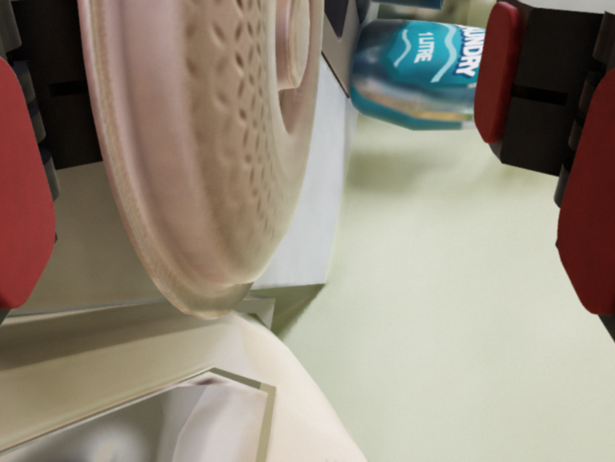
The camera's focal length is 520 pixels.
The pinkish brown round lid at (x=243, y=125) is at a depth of 15.7 cm.
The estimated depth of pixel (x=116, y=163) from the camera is 12.7 cm.
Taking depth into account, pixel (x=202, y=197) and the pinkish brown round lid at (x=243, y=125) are 2.5 cm apart.
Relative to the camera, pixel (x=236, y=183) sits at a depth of 16.5 cm.
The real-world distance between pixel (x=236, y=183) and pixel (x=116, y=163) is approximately 4.4 cm.
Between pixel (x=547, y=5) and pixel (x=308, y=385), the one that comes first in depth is pixel (x=547, y=5).
